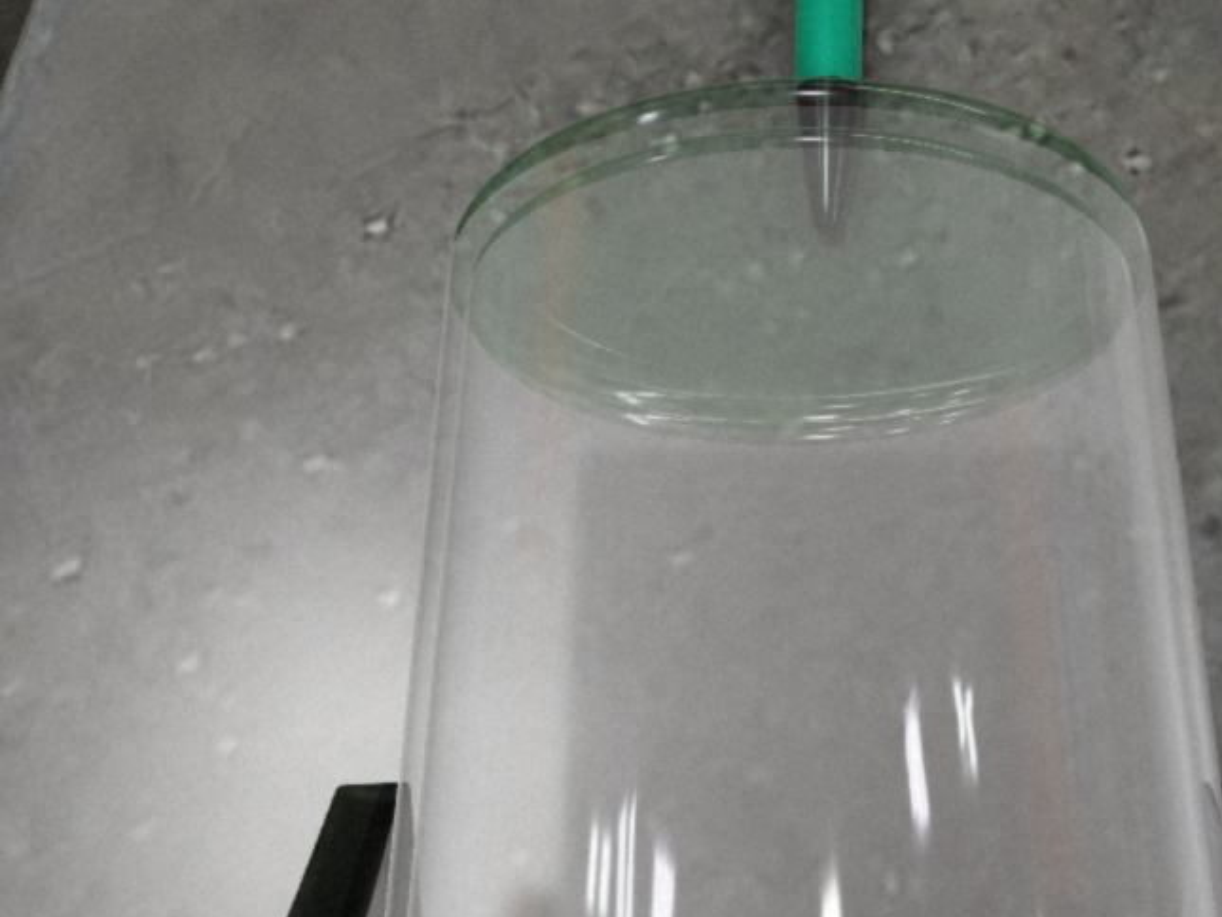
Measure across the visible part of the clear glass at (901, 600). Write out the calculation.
Actual span: about 7.2 cm
Opposite edges: (411, 600), (1196, 600)
Span in the image = 1196 - 411 = 785 px
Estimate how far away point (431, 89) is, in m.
0.264
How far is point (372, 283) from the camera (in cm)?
25.4
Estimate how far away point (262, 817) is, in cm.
23.1
